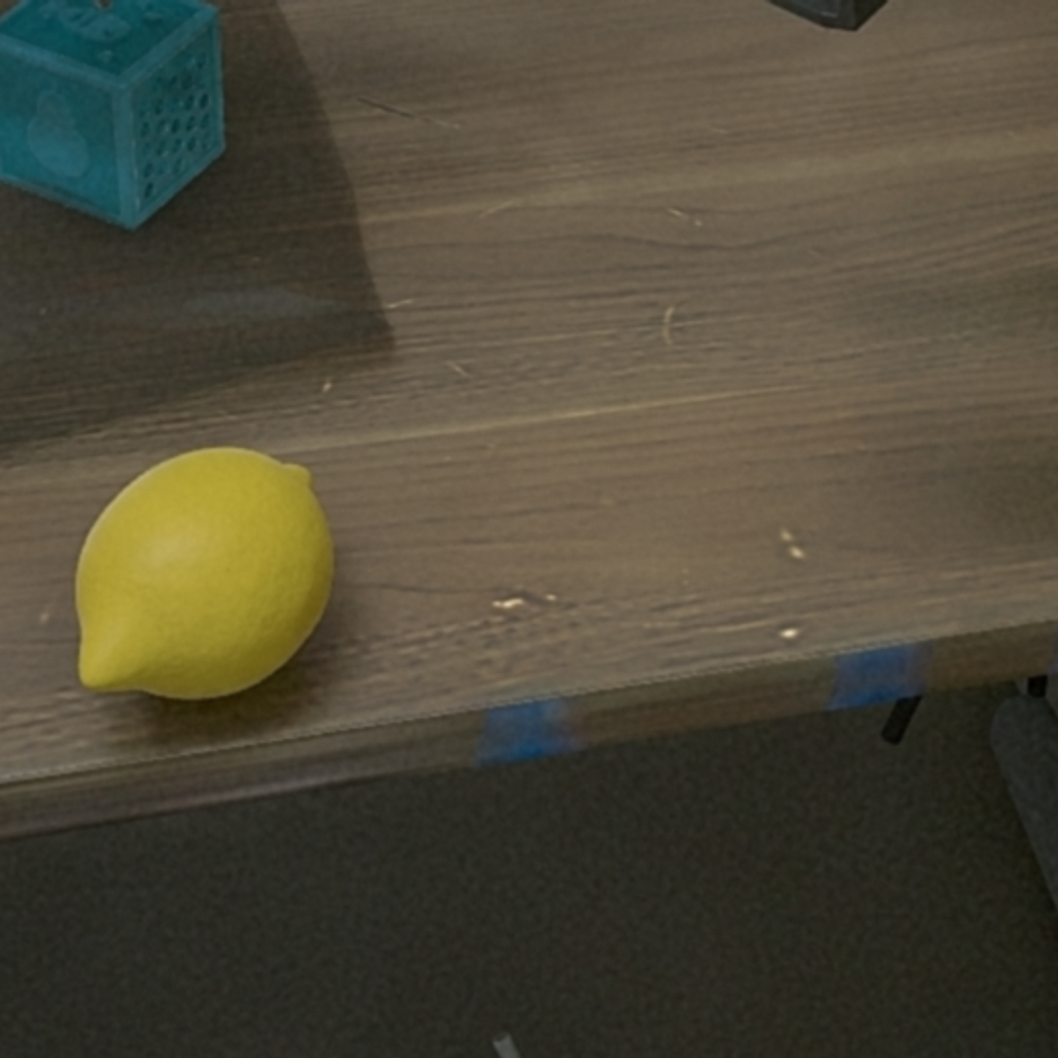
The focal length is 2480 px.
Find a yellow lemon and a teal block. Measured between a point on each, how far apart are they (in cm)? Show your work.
Yellow lemon: at (215, 569), depth ≈ 60.9 cm
Teal block: at (113, 101), depth ≈ 75.1 cm
Difference across the image ≈ 15.6 cm
Depth difference = 75.1 - 60.9 = 14.2 cm
Straight-line distance = √(difference across the image² + depth difference²) = √(15.6² + 14.2²) = 21.1 cm
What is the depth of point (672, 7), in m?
0.907
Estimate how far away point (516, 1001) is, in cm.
166.3
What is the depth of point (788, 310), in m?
0.784
